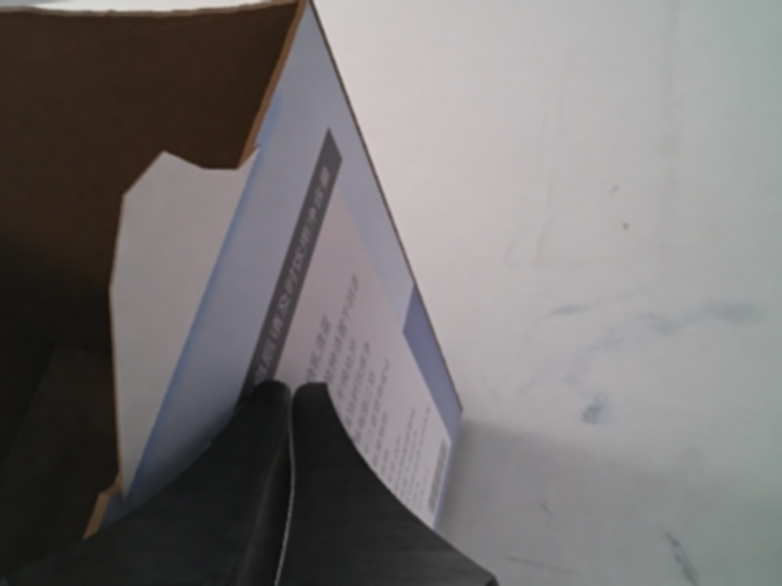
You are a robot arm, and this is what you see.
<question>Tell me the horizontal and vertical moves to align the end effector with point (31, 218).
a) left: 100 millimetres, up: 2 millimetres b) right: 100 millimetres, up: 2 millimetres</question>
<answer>a)</answer>
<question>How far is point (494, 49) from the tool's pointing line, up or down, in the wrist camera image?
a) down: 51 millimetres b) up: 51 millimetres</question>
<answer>b)</answer>
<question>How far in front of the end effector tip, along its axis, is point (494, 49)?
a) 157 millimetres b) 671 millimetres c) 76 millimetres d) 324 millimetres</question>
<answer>d)</answer>
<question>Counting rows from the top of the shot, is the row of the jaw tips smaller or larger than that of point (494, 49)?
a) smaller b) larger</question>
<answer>b)</answer>
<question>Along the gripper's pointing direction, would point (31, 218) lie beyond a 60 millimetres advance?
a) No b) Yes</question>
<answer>b)</answer>
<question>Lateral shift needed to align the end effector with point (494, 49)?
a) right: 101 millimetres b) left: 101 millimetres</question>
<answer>a)</answer>
